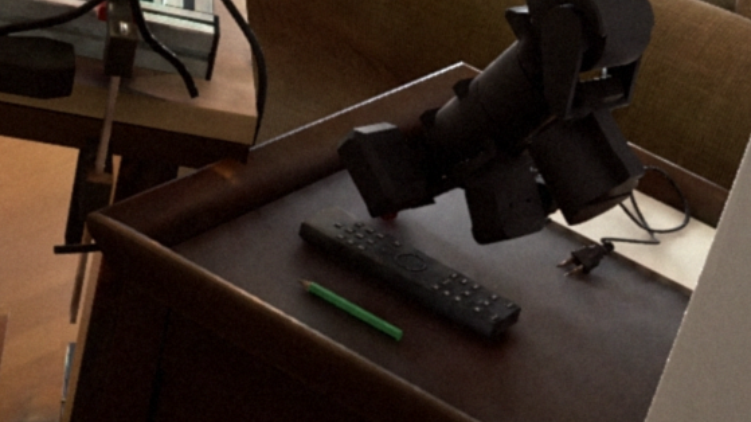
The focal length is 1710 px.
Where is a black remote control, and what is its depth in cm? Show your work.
Location: (367, 247)
Edges: (310, 217), (509, 326)
Size in pixels = √((509 - 310)² + (326 - 217)²) = 227 px
Actual size ≈ 17.2 cm
Depth = focal length · actual size / size in pixels = 1710 · 17.2 / 227 = 129.6 cm
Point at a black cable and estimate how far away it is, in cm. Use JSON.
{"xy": [587, 258], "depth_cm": 132.2}
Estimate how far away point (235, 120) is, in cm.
124.6
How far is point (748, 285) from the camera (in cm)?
72.5
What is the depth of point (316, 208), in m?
1.298
